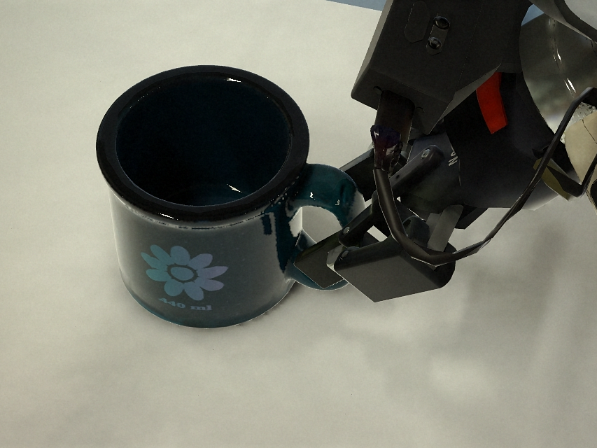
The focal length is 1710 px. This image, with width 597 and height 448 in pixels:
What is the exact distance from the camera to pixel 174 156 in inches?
35.30

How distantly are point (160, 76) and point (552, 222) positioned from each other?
0.226 m

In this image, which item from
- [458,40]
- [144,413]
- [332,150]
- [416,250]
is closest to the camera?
[416,250]

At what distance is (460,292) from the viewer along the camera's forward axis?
0.888 meters

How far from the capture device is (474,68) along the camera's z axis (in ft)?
2.244

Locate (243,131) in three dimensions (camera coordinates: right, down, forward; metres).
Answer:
(-0.029, -0.048, 0.883)

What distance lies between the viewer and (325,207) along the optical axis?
2.708 feet

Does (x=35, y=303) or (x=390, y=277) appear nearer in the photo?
(x=390, y=277)

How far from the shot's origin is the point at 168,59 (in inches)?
39.37

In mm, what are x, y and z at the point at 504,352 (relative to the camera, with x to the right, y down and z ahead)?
(104, 65, 864)

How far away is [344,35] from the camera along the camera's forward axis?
1013 mm

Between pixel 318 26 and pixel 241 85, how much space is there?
6.74 inches

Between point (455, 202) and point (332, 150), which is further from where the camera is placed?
point (332, 150)

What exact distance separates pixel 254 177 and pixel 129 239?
9.3cm

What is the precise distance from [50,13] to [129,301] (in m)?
0.226

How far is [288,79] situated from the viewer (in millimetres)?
989

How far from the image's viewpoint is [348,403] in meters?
0.844
